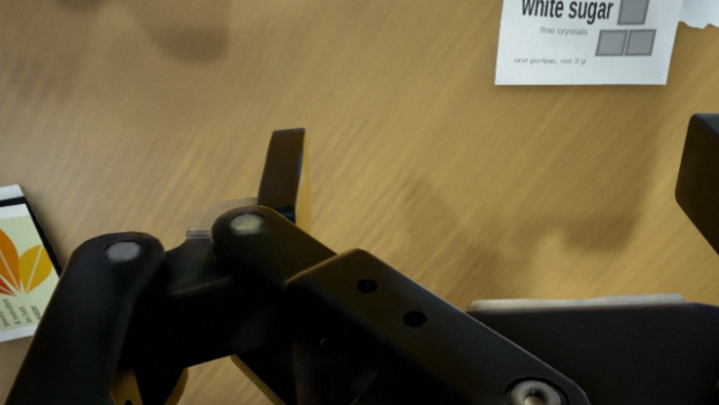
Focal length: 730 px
Depth order question: does pixel <346, 360> come after pixel <448, 182> going away from the camera? -> nope
Let me know the depth of pixel <348, 186>. Report lengths in centimetres. Digits only. -> 24.9
What distance separates pixel <678, 20> from the camera in centimetres? Digits only. -> 22.4
